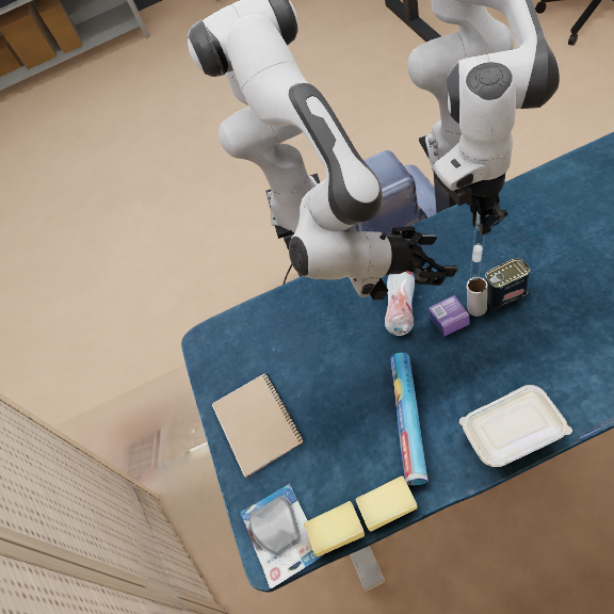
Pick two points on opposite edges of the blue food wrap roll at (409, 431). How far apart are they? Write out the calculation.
Real span ≈ 29.4 cm
Edge pixels: (398, 352), (417, 484)
Span in the image = √((417 − 398)² + (484 − 352)²) = 133 px
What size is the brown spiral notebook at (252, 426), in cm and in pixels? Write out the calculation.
Real span ≈ 15.6 cm
Edge pixels: (228, 440), (287, 408)
Span in the image = √((287 − 228)² + (440 − 408)²) = 67 px
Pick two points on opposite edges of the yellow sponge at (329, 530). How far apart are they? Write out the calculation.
Real span ≈ 10.6 cm
Edge pixels: (309, 539), (358, 518)
Span in the image = √((358 − 309)² + (539 − 518)²) = 53 px
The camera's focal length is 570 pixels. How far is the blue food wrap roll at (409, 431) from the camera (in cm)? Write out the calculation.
Distance from the camera = focal length × real span / span in the image = 570 × 29.4 / 133 = 126.0 cm
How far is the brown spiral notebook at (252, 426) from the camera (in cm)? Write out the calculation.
Distance from the camera = focal length × real span / span in the image = 570 × 15.6 / 67 = 132.7 cm
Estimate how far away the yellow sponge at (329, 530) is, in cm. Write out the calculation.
Distance from the camera = focal length × real span / span in the image = 570 × 10.6 / 53 = 114.0 cm
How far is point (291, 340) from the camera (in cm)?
145.6
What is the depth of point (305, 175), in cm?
154.8
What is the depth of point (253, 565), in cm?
116.8
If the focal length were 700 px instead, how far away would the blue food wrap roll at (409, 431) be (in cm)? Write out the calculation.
Distance from the camera = focal length × real span / span in the image = 700 × 29.4 / 133 = 154.7 cm
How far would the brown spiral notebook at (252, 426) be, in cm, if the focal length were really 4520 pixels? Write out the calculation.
Distance from the camera = focal length × real span / span in the image = 4520 × 15.6 / 67 = 1052.4 cm
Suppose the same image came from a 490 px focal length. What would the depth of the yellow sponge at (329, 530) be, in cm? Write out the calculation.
Distance from the camera = focal length × real span / span in the image = 490 × 10.6 / 53 = 98.0 cm
